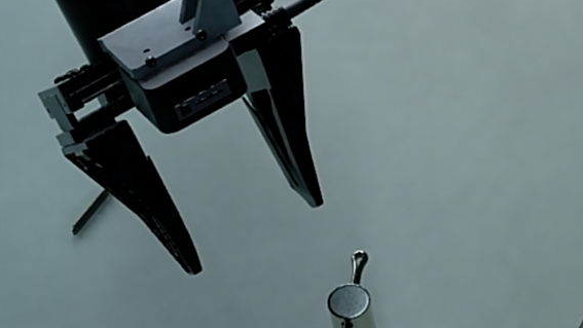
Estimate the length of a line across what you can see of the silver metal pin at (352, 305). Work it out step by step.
Real size ≈ 2.0 cm
Edge pixels: (328, 305), (371, 305)
Apparent size = 371 − 328 = 43 px
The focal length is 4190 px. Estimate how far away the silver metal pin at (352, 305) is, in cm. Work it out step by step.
Distance = focal length × real size ÷ apparent size = 4190 × 2.0 ÷ 43 = 194.9 cm
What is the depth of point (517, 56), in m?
2.100
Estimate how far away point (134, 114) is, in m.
2.103
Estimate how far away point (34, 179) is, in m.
2.082
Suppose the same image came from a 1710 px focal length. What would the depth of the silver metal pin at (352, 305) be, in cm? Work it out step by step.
Distance = focal length × real size ÷ apparent size = 1710 × 2.0 ÷ 43 = 79.5 cm
